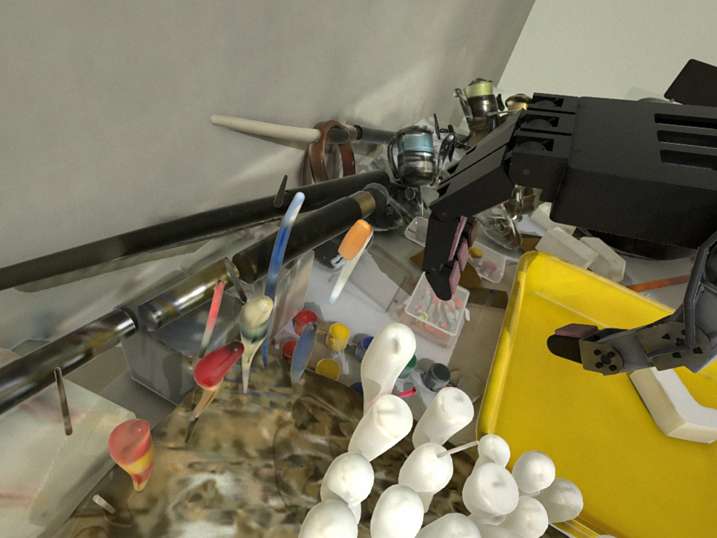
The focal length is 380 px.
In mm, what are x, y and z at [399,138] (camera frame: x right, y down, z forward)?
(52, -163, 472)

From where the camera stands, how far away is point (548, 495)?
0.18m

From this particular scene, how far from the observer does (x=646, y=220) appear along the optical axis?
207 mm

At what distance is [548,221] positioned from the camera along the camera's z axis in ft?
1.83

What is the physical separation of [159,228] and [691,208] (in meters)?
0.30

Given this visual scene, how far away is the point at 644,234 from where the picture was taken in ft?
0.70

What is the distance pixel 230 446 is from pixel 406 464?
0.10m

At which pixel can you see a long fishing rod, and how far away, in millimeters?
[90,253], 199 millimeters

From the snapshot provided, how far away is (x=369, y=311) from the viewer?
36.3cm

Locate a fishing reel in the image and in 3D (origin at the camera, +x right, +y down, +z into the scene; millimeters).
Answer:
(400,193), at (54, -95, 477)

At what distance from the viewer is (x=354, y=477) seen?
0.14 m

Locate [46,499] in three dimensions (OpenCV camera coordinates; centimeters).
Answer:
(-13.5, 10.0, 16.6)

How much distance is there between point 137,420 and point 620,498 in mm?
335

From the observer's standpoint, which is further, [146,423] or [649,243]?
[649,243]

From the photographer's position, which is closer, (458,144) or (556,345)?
(556,345)

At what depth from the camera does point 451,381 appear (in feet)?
1.07

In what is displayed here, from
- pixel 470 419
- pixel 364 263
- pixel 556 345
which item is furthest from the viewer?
pixel 364 263

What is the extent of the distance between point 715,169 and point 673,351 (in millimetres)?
109

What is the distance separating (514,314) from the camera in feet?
1.10
